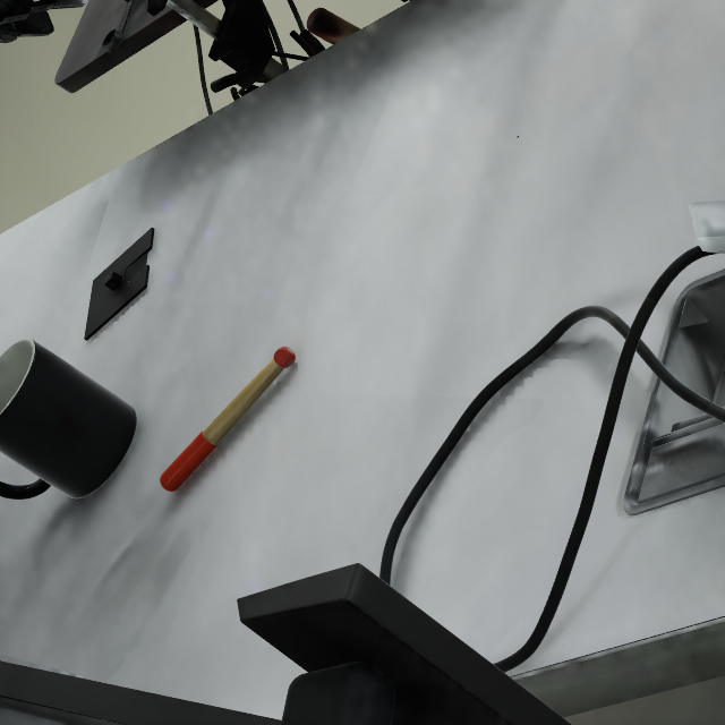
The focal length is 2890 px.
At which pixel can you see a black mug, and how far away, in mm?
(80, 427), 2113 mm

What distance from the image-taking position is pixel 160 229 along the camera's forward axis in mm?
2338

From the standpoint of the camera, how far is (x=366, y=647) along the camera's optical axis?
95.2cm

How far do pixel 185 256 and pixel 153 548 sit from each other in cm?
33.3

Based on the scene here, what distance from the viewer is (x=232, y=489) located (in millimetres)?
1961

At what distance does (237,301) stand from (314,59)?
252 millimetres

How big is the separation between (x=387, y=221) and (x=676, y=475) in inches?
20.11

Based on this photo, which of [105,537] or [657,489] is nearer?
[657,489]

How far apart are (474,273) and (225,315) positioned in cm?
32.5

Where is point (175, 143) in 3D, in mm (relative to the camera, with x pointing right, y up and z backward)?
(-157, 184, -2423)

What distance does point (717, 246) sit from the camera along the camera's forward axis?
1.51m

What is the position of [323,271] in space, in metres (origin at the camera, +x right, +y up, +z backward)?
(-0.028, 0.064, -2.046)

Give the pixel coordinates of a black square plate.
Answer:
(119, 288)

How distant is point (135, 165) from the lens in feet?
8.09

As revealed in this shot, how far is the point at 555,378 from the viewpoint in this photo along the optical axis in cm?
170.4

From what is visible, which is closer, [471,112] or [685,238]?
[685,238]

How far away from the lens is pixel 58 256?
2490mm

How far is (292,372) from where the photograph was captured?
199.2 cm

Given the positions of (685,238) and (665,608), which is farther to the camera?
(685,238)
